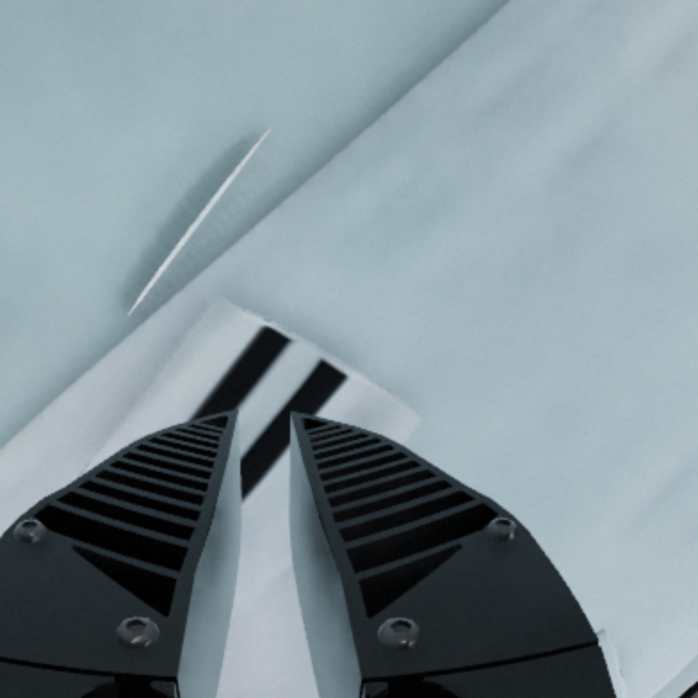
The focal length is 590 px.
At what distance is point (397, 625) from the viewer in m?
0.050

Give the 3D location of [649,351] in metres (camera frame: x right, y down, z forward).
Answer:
(0.089, 0.003, 0.161)

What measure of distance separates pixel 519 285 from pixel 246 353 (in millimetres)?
74

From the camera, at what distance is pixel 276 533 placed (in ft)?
0.513

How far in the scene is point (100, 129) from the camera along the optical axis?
152mm

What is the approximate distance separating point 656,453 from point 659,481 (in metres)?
0.011

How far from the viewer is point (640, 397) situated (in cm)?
16.3

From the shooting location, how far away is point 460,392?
157mm

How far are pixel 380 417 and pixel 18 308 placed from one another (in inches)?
4.37

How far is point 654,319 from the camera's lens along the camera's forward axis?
15.9cm

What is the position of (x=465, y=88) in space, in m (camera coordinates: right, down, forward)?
(0.034, -0.070, 0.148)

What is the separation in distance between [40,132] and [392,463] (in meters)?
0.142

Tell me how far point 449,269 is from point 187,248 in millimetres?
73

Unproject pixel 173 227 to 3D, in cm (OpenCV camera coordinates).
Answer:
(-4.9, -3.4, 15.9)

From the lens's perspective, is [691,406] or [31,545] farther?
[691,406]

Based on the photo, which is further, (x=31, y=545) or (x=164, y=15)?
(x=164, y=15)

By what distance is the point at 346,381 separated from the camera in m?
0.149

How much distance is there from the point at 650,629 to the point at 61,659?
21.3cm

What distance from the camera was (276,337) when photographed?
14.8cm

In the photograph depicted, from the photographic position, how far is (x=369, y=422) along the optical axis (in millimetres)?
154
